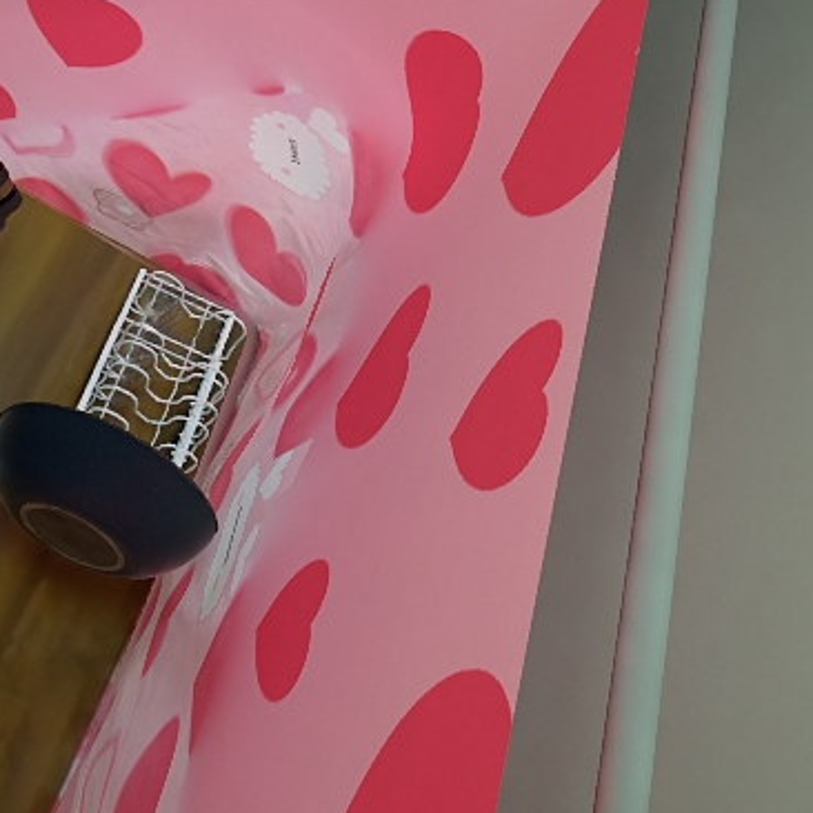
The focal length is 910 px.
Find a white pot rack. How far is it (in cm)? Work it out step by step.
Pixel: (205, 389)
Endpoints: (106, 340), (224, 394)
Span in pixels = √((224 − 106)² + (394 − 340)²) = 130 px
Real span ≈ 21.0 cm
Distance = focal length × real span / span in pixels = 910 × 21.0 / 130 = 147.0 cm
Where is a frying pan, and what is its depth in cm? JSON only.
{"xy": [41, 478], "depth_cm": 101.7}
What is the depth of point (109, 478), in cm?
100.5
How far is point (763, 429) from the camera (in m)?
0.824
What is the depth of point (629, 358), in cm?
107.6
